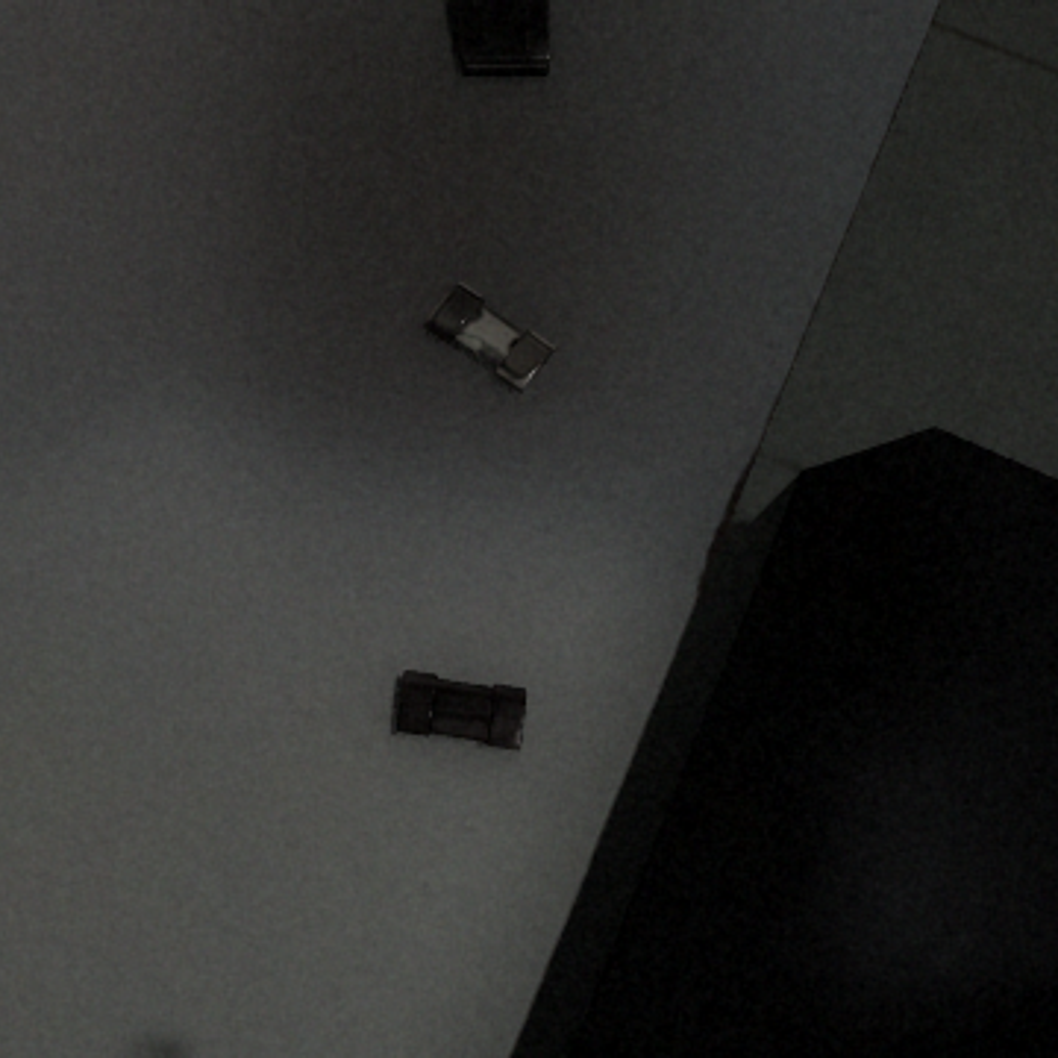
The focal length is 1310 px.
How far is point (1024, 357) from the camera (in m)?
1.056
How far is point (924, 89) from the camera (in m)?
1.135
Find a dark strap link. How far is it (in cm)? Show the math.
Pixel: (498, 721)
Endpoints: (400, 700), (522, 719)
Apparent span = sqrt((522 - 400)^2 + (719 - 700)^2) = 123 px
Physical span ≈ 1.9 cm
Distance = focal length * physical span / apparent span = 1310 * 1.9 / 123 = 20.2 cm
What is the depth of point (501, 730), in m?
0.201
